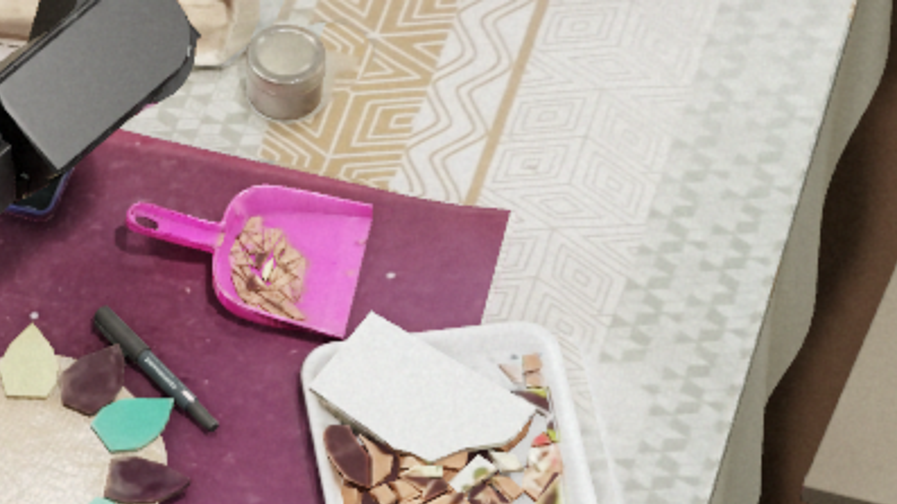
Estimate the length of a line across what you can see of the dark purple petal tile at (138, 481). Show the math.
Actual size ≈ 6.1 cm
Edge pixels: (106, 481), (189, 481)
Size in pixels = 189 - 106 = 83 px
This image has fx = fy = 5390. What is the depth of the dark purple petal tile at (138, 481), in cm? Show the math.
Distance from the camera = focal length * actual size / size in pixels = 5390 * 6.1 / 83 = 396.1 cm
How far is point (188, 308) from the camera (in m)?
4.124
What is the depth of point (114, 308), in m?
4.120
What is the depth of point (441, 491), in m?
4.010
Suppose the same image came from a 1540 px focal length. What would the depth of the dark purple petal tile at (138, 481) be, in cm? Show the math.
Distance from the camera = focal length * actual size / size in pixels = 1540 * 6.1 / 83 = 113.2 cm
